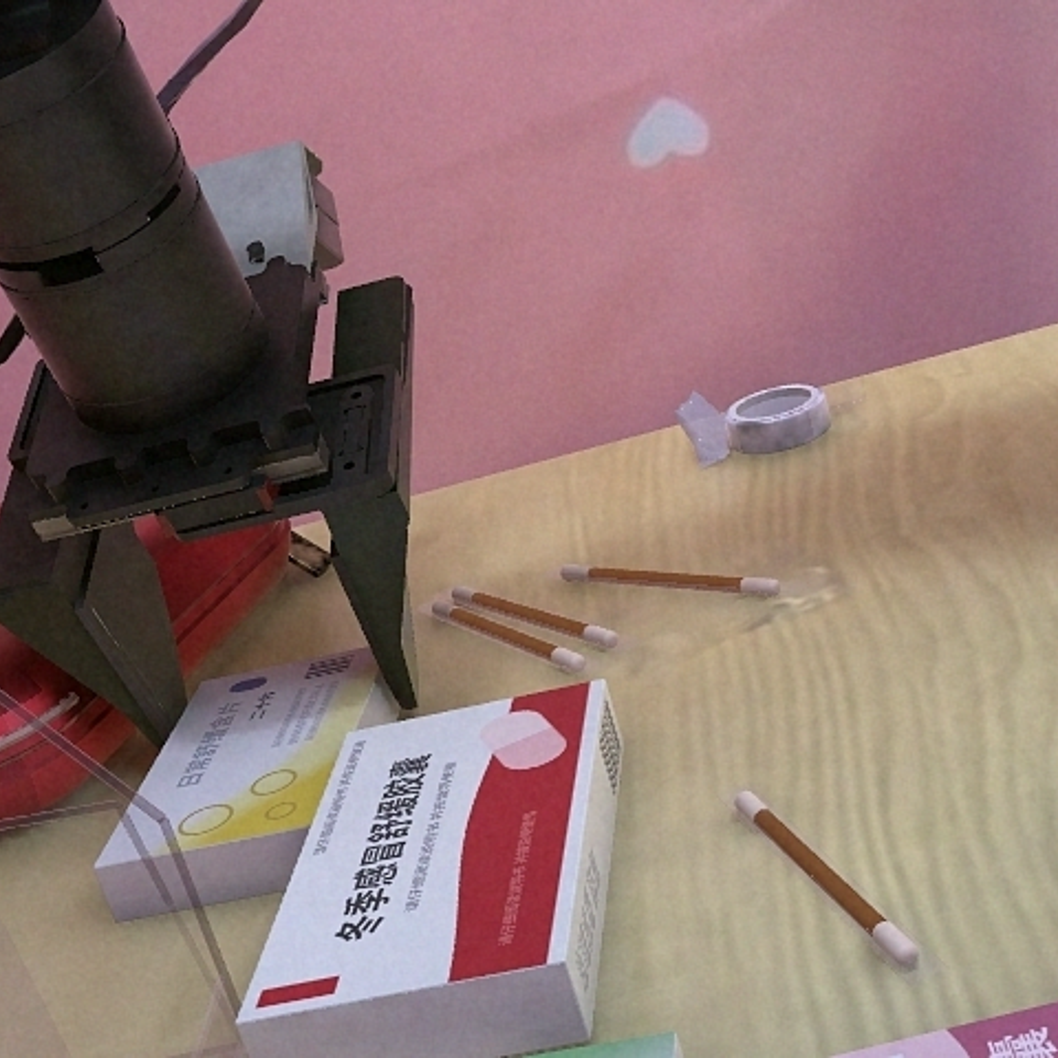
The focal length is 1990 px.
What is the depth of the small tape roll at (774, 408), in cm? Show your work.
Physical span ≈ 6.8 cm
Edge pixels: (685, 432), (865, 394)
Span in pixels = √((865 - 685)² + (432 - 394)²) = 184 px
Distance from the camera = focal length × physical span / span in pixels = 1990 × 6.8 / 184 = 73.5 cm
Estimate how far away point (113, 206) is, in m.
0.483
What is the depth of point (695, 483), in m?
0.684
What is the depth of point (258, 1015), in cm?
40.6
